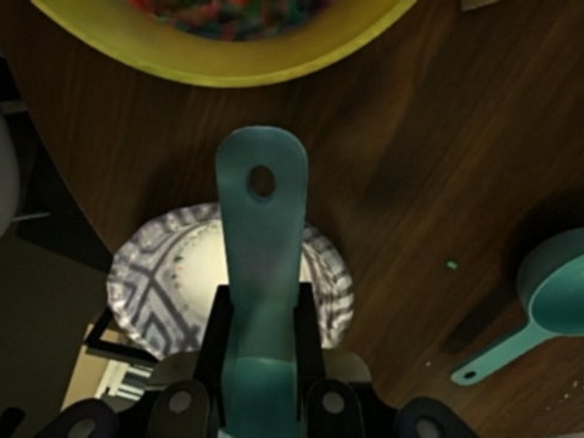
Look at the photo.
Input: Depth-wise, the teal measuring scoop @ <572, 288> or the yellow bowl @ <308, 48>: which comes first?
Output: the yellow bowl
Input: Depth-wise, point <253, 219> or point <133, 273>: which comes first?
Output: point <253, 219>
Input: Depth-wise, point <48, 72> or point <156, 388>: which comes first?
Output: point <156, 388>
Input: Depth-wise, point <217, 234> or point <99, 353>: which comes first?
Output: point <217, 234>
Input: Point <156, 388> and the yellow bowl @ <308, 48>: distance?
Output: 12.2 cm
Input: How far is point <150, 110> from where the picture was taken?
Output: 16.9 cm
